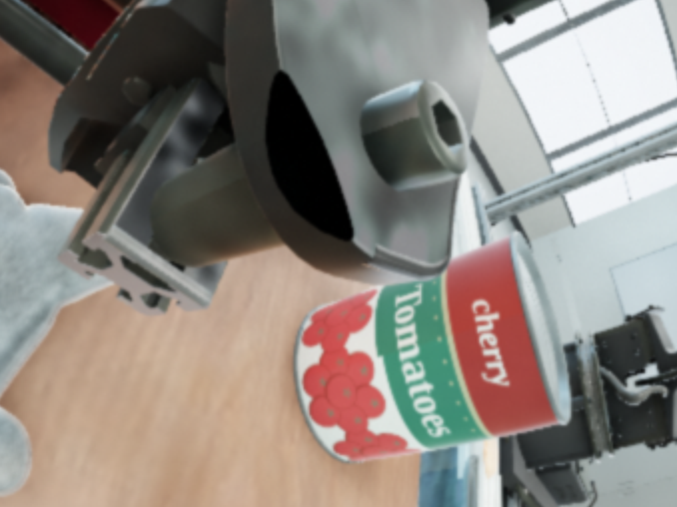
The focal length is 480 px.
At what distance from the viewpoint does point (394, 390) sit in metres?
0.14

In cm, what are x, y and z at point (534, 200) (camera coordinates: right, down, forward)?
(22.8, -6.3, 52.2)

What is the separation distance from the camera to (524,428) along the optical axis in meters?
0.13

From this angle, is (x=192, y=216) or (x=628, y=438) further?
(x=628, y=438)

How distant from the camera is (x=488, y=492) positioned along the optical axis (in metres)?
0.27

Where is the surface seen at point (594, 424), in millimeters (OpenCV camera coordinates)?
(186, 114, 291)

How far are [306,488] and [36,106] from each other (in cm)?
14.3

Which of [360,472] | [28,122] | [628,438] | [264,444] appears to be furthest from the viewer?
[628,438]

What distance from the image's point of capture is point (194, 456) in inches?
4.41

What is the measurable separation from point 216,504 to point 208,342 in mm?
46

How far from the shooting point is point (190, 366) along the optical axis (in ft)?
0.40

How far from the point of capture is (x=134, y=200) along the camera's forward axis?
29mm

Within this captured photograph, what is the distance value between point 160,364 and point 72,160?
67 millimetres

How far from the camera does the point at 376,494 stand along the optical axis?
17.5cm

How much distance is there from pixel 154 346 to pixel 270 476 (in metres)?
0.05

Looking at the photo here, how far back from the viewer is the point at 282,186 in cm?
2.0

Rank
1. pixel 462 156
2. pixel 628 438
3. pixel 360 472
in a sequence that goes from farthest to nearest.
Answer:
pixel 628 438, pixel 360 472, pixel 462 156

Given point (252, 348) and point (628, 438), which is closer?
point (252, 348)

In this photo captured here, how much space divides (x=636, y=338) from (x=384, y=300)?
0.27 metres

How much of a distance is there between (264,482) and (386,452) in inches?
1.75

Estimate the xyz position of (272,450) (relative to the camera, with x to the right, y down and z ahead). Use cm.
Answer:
(-1.9, 6.0, 13.7)

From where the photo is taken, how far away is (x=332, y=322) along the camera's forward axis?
160 millimetres
